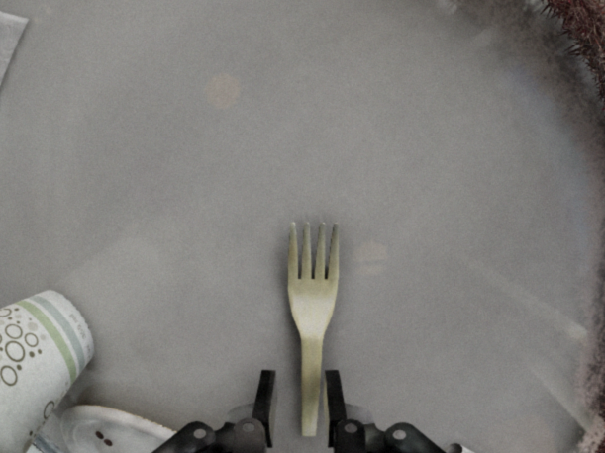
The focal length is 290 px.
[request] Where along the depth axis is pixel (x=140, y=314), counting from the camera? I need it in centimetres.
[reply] approx. 15.0 cm
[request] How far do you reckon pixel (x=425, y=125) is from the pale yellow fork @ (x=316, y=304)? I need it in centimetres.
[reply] approx. 10.3 cm
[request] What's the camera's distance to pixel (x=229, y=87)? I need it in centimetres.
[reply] approx. 12.5 cm
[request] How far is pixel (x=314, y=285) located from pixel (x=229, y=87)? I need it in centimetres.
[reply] approx. 10.4 cm
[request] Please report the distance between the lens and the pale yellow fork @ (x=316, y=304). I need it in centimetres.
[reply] approx. 14.0 cm
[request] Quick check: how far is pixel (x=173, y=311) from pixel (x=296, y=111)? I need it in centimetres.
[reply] approx. 12.4 cm
